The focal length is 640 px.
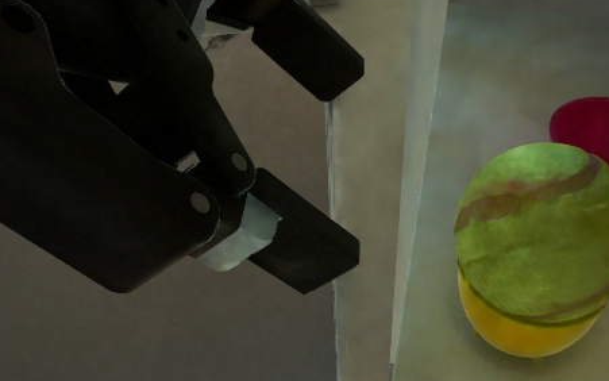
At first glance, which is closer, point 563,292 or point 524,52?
point 563,292

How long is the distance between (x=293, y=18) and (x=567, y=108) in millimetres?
159

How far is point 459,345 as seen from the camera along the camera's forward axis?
246 mm

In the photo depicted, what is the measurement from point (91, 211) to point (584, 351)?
200 millimetres

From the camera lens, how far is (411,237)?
0.60 metres

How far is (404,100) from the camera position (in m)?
0.46

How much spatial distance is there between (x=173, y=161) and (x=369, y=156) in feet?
1.13

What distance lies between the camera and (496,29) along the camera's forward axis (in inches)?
16.52

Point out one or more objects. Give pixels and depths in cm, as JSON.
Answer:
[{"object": "tennis ball", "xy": [546, 251], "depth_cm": 18.8}]

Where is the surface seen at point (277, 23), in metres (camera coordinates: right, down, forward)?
(-0.009, -0.056, 0.218)

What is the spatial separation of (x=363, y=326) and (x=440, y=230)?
37.7 centimetres

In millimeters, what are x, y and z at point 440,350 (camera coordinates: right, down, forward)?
(54, 63, 245)

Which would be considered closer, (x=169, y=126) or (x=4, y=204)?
(x=4, y=204)

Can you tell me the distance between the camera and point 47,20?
0.13 metres

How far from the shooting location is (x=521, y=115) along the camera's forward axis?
0.35 meters

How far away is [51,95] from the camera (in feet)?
0.37

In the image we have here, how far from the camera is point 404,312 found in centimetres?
26.0
